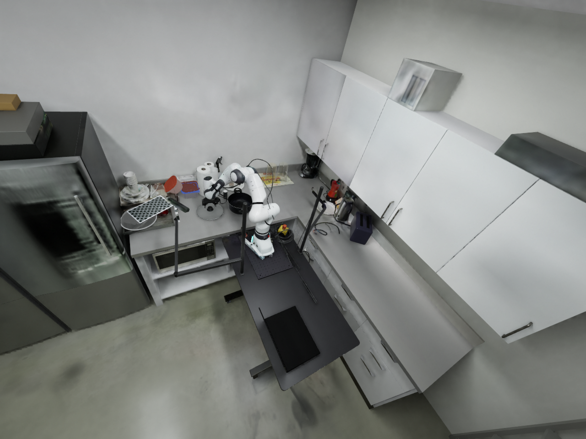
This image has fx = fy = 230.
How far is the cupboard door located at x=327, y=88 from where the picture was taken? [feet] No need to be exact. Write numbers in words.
Seven feet.
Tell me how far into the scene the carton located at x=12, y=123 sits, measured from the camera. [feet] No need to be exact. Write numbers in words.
Four feet.
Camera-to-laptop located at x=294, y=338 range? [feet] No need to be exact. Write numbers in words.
Five feet.
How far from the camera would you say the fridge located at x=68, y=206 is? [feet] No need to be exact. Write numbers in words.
Four feet.
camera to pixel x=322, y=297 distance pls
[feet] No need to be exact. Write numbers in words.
Six feet.
